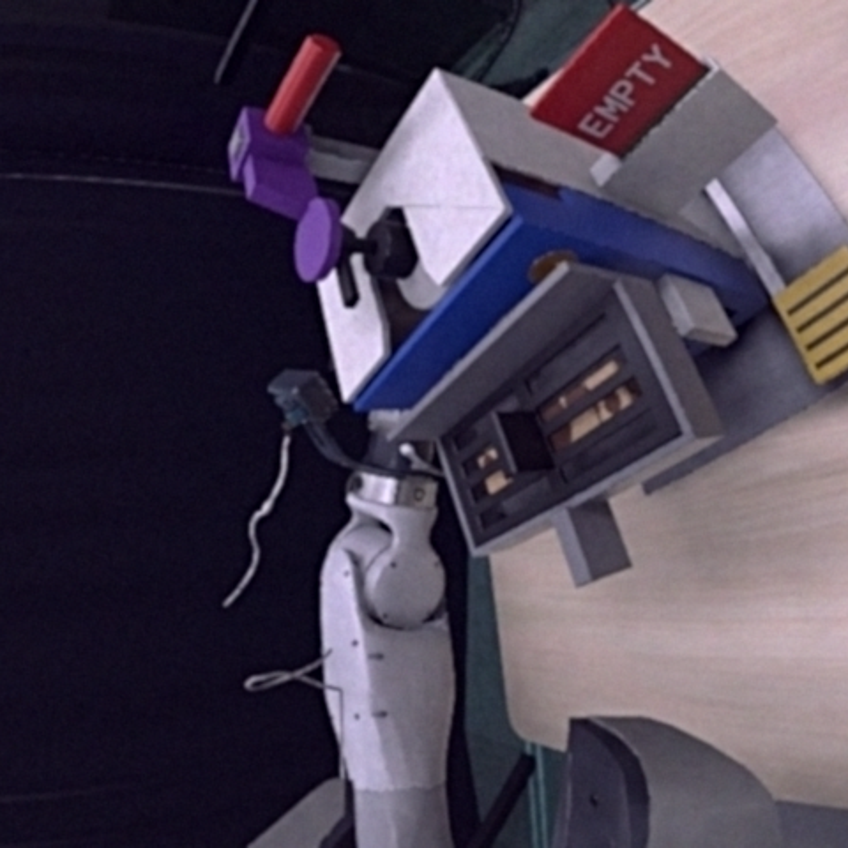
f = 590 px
Prompt: Moving forward 200 millimetres along where it's aimed, does the hand stay short of the sign at pixel <610, 115>?
Response: No.

Prompt: Fingertips to the dark grey slotted tray at pixel <520, 426>, what's the distance?
Response: About 167 millimetres.

Prompt: How far apart sideways are the gripper tips and the point at <704, 80>, and in what direction?
Response: 108 millimetres to the right.

Prompt: What's the left-right and up-down distance between where the gripper is pointing and the sign at pixel <610, 115>?
Response: 70 millimetres to the right and 200 millimetres up.

Prompt: Which way is the point at <389, 393>, left or right of the gripper jaws?
Response: Left.

